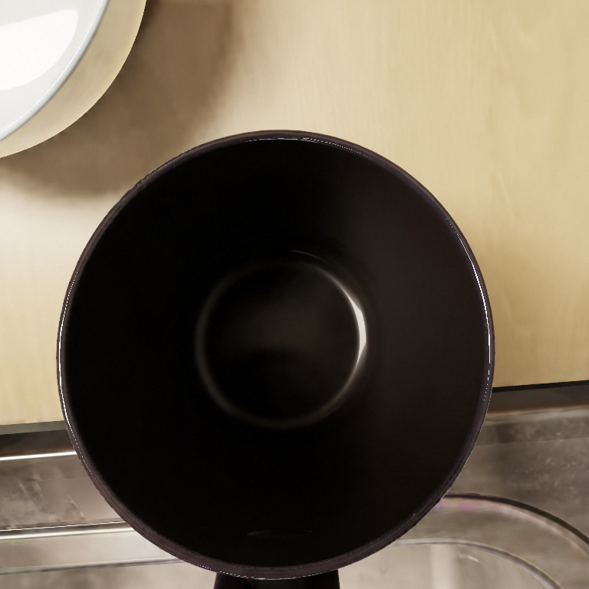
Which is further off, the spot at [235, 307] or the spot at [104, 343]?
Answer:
the spot at [235, 307]
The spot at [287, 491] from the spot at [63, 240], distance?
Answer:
15.6 centimeters
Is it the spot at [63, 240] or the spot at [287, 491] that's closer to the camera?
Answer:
the spot at [287, 491]
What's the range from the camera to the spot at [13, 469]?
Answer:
23.8 centimeters
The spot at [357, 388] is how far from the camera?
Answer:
18.2 centimeters
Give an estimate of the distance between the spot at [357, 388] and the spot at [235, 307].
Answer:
6.1 centimeters
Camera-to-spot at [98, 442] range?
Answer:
8.9 centimeters
